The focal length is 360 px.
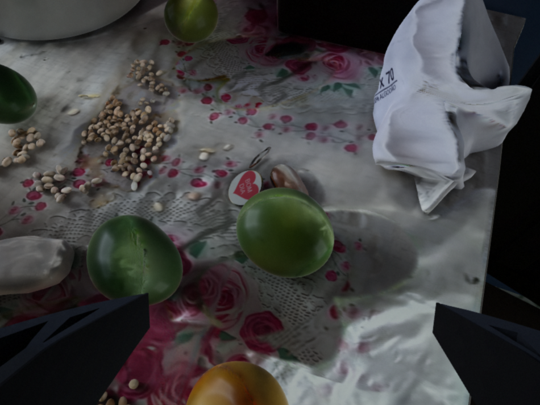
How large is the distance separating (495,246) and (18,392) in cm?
72.2

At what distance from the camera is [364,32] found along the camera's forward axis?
450 millimetres

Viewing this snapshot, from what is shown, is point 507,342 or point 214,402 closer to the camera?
point 507,342

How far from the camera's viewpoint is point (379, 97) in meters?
0.39

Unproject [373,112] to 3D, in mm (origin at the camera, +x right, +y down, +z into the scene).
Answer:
(117, -101, 401)

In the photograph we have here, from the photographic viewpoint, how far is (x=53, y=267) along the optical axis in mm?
303

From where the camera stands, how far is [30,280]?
296 millimetres

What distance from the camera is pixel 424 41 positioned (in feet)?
1.12

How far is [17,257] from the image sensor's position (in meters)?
0.31

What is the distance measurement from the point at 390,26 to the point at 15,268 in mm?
456

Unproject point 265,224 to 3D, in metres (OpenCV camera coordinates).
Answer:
(-0.003, 0.017, 0.286)

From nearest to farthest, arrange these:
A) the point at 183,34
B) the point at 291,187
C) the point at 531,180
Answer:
1. the point at 291,187
2. the point at 183,34
3. the point at 531,180

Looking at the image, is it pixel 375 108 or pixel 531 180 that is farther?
pixel 531 180

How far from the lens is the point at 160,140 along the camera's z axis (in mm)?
395

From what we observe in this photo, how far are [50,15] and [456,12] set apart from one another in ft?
1.48

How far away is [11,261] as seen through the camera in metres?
0.30

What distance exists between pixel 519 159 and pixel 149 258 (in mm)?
493

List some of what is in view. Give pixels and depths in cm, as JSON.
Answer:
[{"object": "dark brown basket", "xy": [297, 7], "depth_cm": 45.4}, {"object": "white cloth", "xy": [470, 101], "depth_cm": 36.0}]
